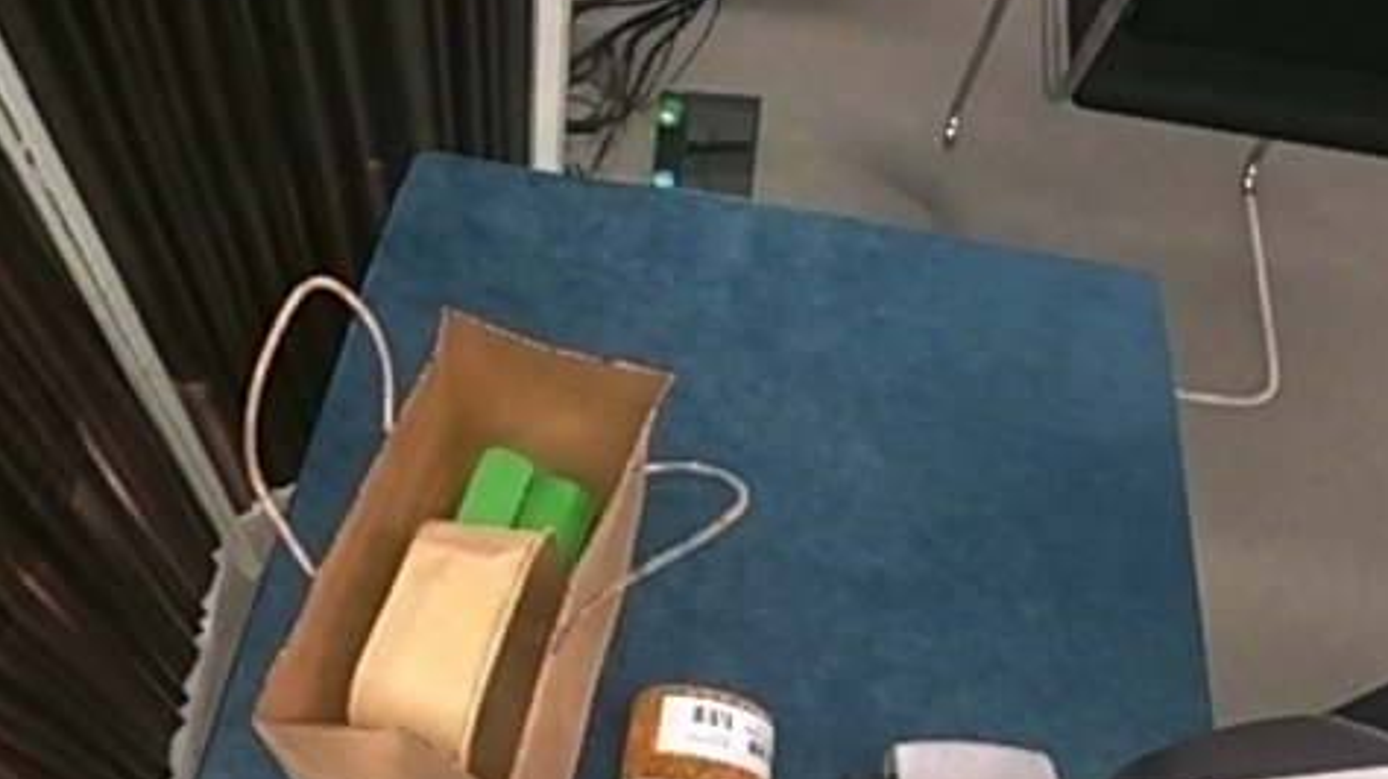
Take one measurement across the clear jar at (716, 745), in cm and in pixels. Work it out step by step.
Physical size ≈ 7.7 cm
Endpoints: (629, 729), (769, 755)
Size in pixels = √((769 - 629)² + (755 - 729)²) = 142 px
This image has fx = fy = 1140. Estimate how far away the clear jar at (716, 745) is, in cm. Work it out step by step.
Distance = focal length × physical size / size in pixels = 1140 × 7.7 / 142 = 61.8 cm
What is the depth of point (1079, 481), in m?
0.789
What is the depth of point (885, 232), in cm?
90.3
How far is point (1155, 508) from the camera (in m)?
0.779
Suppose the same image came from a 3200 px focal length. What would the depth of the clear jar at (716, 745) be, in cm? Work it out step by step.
Distance = focal length × physical size / size in pixels = 3200 × 7.7 / 142 = 173.5 cm
